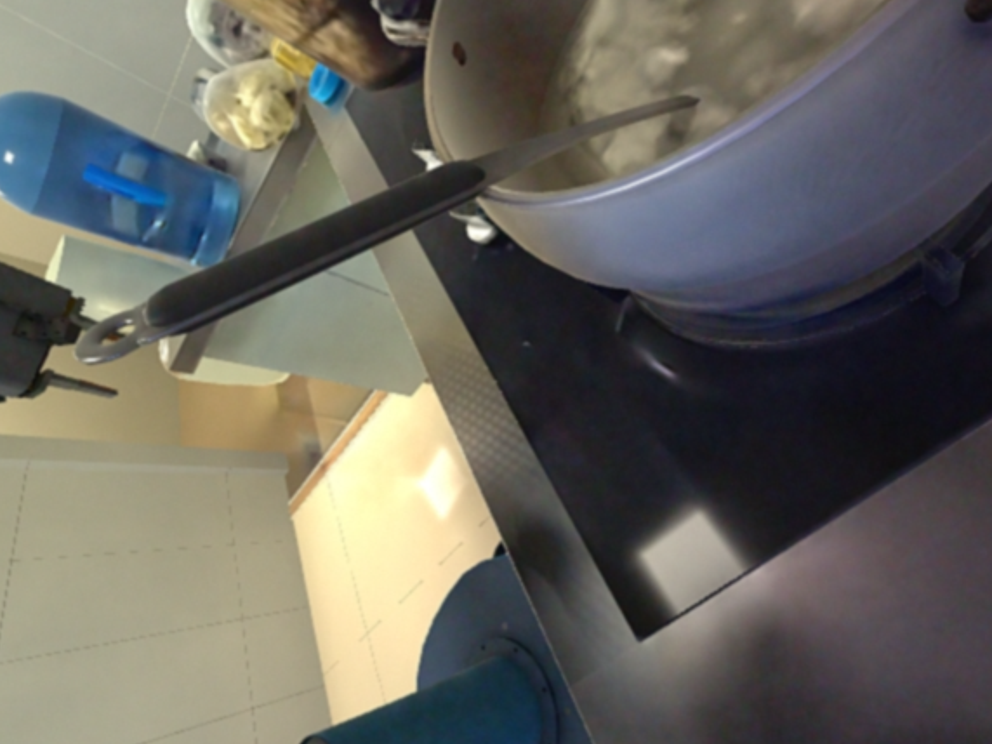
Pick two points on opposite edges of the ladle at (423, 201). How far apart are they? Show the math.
Physical size: about 20.6 cm
Endpoints: (74, 354), (650, 102)
Apparent size = sqrt((650 - 74)^2 + (354 - 102)^2) = 629 px
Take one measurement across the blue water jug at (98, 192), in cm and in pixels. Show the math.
Physical size: about 18.0 cm
Endpoints: (86, 231), (121, 125)
Apparent size = sqrt((121 - 86)^2 + (231 - 125)^2) = 112 px
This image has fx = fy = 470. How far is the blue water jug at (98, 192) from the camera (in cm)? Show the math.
Distance = focal length * physical size / apparent size = 470 * 18.0 / 112 = 75.5 cm
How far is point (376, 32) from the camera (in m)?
0.373
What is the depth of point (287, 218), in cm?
92.9
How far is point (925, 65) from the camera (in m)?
0.095
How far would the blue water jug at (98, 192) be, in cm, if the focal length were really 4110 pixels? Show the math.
Distance = focal length * physical size / apparent size = 4110 * 18.0 / 112 = 660.5 cm
